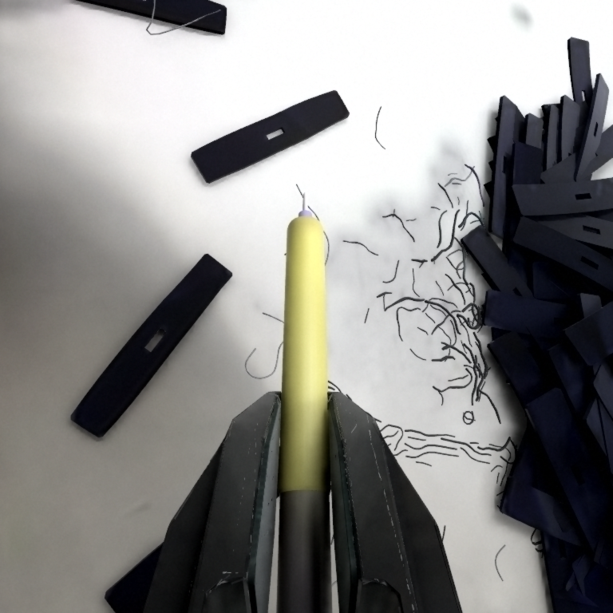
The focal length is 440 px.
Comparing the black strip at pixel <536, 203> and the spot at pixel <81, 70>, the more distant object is the black strip at pixel <536, 203>.
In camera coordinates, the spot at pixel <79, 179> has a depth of 20.5cm.
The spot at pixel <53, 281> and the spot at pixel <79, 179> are 5.0cm apart.
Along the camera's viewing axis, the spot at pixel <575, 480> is 23.9cm out.
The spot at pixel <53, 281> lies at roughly 19.5cm from the camera.
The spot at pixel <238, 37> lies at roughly 24.0cm from the camera.
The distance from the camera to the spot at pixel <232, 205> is 22.4cm.
